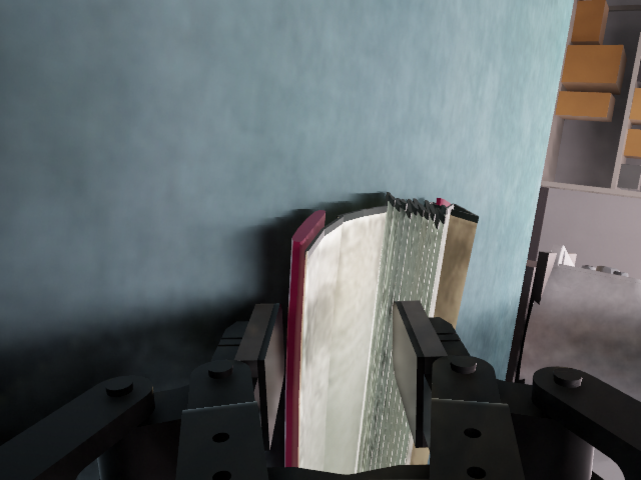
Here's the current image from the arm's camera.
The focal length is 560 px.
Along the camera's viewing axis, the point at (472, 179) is 0.309 meters out.
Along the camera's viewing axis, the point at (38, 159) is 0.098 meters out.
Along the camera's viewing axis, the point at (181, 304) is 0.134 meters out.
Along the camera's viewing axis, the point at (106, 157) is 0.110 meters out.
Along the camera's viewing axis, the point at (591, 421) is 0.093 meters out.
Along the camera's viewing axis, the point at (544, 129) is 0.444 meters out.
